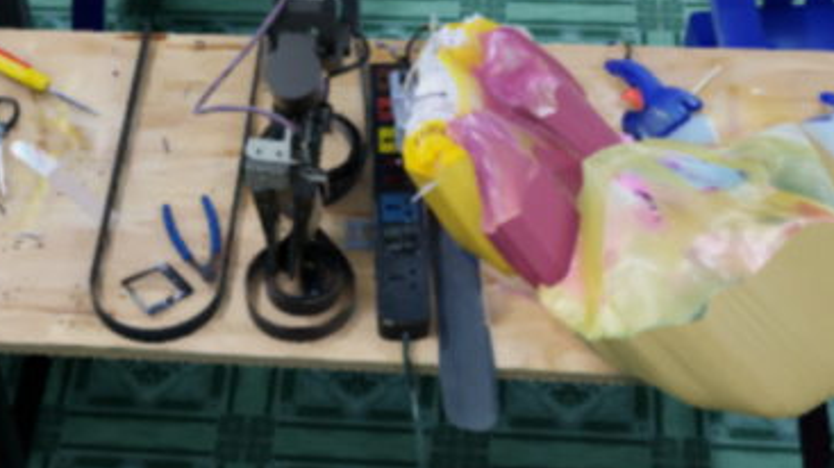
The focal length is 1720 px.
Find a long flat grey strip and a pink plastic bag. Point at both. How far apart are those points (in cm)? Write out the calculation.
Long flat grey strip: pixel (476, 364), depth ≈ 175.8 cm
Pink plastic bag: pixel (544, 139), depth ≈ 186.2 cm
Difference across the image ≈ 24.8 cm
Depth difference = 186.2 − 175.8 = 10.4 cm
Total distance = √(difference across the image² + depth difference²) = √(24.8² + 10.4²) = 26.9 cm
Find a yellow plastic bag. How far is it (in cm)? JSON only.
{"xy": [753, 328], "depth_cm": 168.7}
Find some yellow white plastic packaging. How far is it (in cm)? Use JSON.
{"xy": [439, 85], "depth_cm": 186.8}
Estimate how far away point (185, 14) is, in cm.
294.2
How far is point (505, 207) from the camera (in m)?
1.764
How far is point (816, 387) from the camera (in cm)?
169.9
